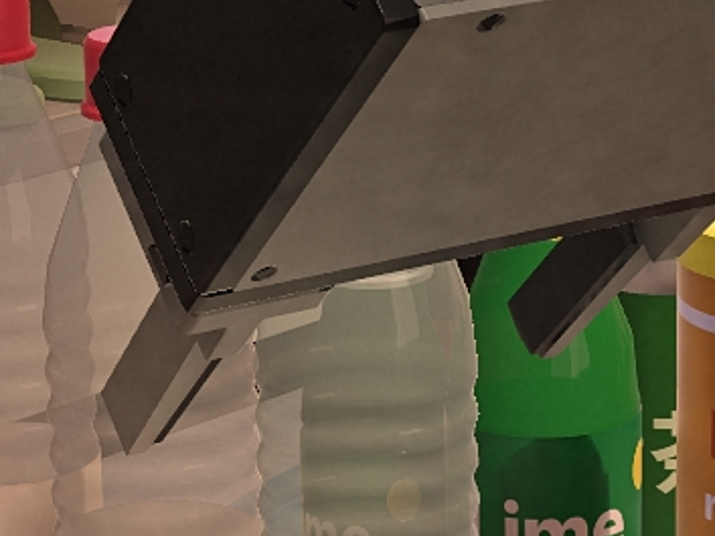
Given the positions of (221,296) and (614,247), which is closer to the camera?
(221,296)

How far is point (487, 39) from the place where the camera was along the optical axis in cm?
45.9

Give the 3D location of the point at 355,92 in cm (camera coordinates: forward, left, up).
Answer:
(45.7, 0.0, 2.4)

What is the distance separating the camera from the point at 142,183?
20.15 inches

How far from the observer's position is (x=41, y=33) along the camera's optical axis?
2.521 meters

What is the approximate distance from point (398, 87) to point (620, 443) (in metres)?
0.444

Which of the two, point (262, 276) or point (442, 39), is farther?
point (262, 276)

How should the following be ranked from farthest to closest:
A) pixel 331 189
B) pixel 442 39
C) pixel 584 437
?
pixel 584 437 > pixel 331 189 > pixel 442 39

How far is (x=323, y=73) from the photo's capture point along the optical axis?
1.505 feet

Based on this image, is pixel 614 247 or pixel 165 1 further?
pixel 614 247

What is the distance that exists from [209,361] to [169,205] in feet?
0.239

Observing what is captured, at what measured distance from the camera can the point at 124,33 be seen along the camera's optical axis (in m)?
0.508

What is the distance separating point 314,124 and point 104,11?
2107 mm

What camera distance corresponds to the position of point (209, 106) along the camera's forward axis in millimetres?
489

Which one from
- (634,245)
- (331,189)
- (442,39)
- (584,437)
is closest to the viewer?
(442,39)

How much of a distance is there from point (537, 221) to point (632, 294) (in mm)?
462

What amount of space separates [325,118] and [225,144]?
2.9 centimetres

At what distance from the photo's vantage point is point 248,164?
48.2cm

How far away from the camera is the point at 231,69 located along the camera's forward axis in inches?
18.93

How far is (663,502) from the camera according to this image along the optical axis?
1005 mm

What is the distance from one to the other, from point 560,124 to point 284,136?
49 mm

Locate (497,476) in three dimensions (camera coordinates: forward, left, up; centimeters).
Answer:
(89.2, -3.8, -5.7)

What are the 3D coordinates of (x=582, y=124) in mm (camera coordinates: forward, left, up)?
(502, -34, 22)
